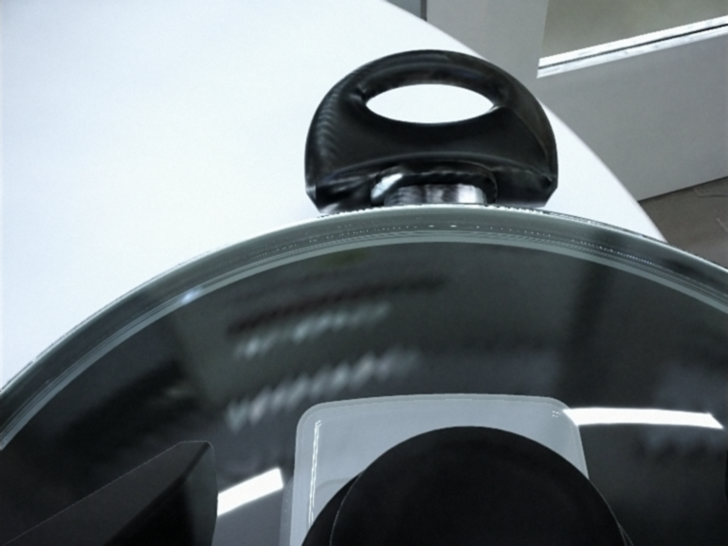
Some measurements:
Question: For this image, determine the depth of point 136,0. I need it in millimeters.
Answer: Roughly 516 mm from the viewpoint.

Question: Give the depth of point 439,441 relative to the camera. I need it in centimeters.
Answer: 13 cm or so.

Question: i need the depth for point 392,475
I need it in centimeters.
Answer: Approximately 12 cm.

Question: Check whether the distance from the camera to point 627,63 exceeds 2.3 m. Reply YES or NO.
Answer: NO

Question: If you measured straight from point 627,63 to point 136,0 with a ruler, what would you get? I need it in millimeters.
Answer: My estimate is 802 mm.

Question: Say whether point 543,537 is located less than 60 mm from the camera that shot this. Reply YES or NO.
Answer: NO

